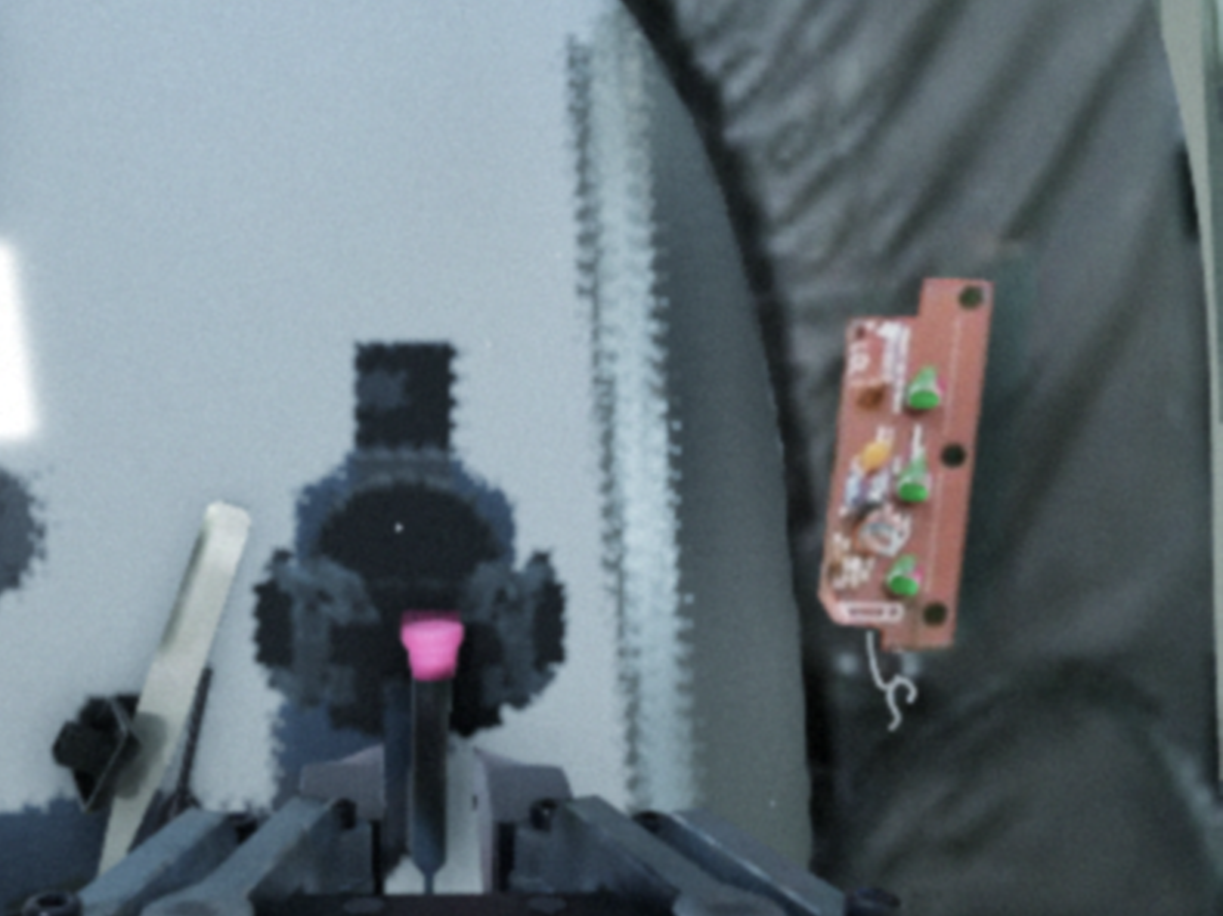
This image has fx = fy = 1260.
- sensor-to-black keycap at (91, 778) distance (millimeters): 242
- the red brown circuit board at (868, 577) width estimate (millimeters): 27
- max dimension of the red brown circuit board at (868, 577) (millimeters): 71
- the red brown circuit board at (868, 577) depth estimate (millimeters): 240
